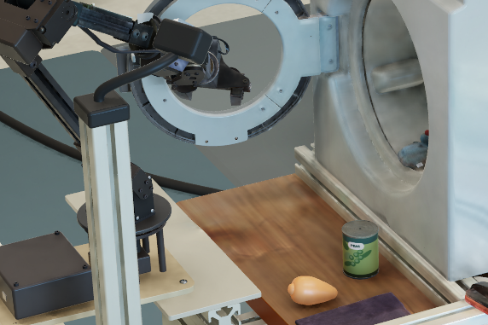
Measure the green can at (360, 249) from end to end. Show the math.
Actual size ≈ 7.0 cm
Endpoints: (360, 220), (360, 279)
Size in pixels = 279 - 220 = 59 px
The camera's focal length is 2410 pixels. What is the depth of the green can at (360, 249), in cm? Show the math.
Depth = focal length · actual size / size in pixels = 2410 · 7.0 / 59 = 285.9 cm
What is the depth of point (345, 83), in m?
2.930
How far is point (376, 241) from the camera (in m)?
2.833
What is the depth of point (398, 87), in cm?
292.7
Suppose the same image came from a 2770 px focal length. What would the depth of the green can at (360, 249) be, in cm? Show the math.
Depth = focal length · actual size / size in pixels = 2770 · 7.0 / 59 = 328.6 cm
